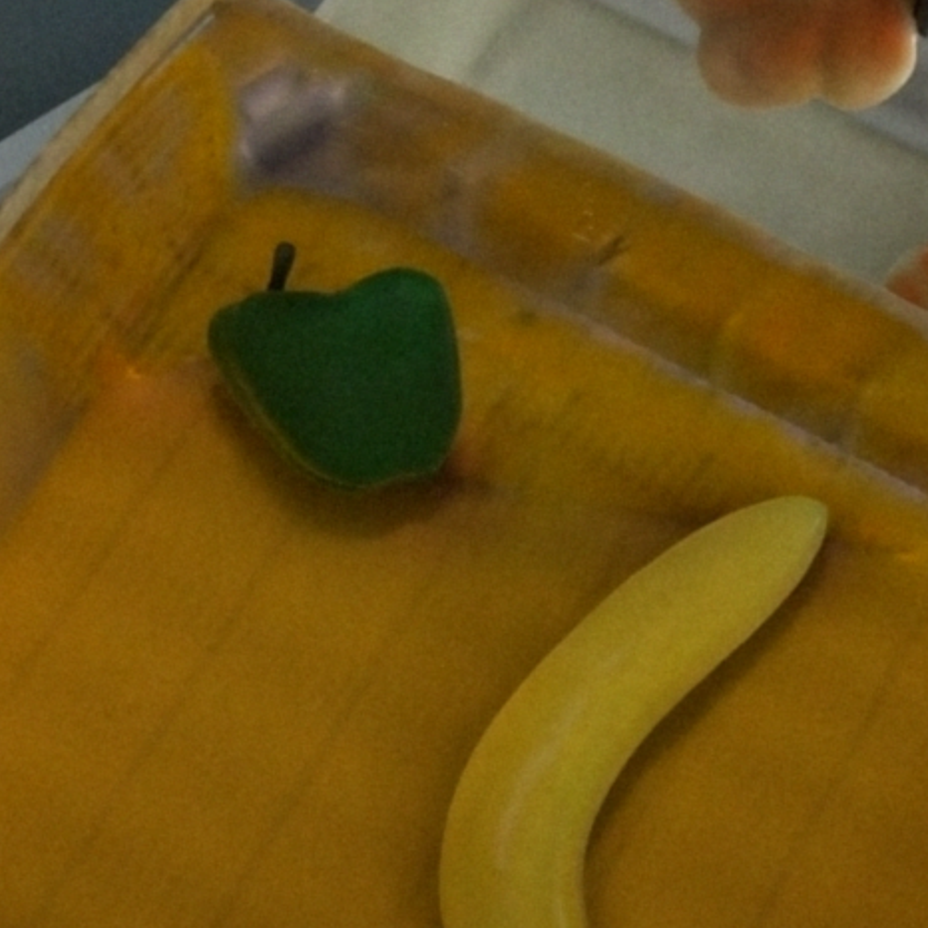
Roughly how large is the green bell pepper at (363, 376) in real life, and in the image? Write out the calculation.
Real span ≈ 7.9 cm
Edges: (207, 344), (463, 398)
Span in pixels = √((463 − 207)² + (398 − 344)²) = 262 px
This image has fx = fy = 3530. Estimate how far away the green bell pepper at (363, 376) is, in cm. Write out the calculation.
Depth = focal length × real span / span in pixels = 3530 × 7.9 / 262 = 106.4 cm
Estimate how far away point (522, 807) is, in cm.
98.4
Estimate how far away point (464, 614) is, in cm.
105.4
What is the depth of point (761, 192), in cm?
134.0
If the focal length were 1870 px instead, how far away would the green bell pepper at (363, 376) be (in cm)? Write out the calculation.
Depth = focal length × real span / span in pixels = 1870 × 7.9 / 262 = 56.4 cm
